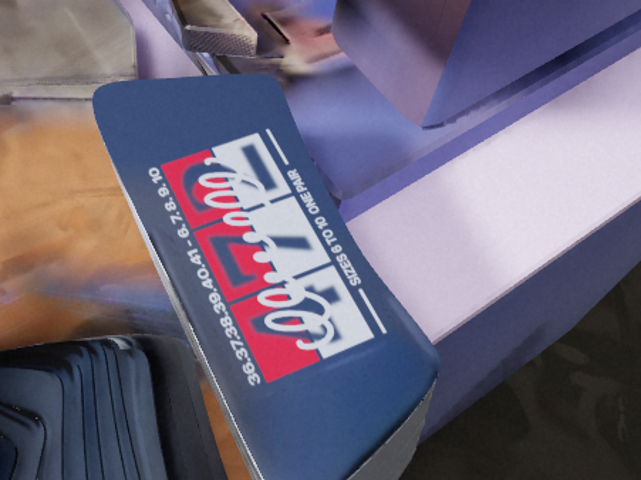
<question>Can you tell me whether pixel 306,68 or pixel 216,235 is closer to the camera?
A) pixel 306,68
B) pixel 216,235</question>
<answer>B</answer>
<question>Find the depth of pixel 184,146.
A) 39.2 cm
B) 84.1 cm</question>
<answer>A</answer>
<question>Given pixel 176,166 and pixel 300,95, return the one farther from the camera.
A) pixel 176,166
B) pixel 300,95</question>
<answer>B</answer>
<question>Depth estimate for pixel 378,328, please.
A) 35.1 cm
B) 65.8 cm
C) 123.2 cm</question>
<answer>A</answer>
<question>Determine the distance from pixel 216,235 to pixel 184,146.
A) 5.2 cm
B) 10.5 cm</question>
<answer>A</answer>
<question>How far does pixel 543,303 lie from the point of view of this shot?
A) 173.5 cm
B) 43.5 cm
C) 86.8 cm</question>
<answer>C</answer>
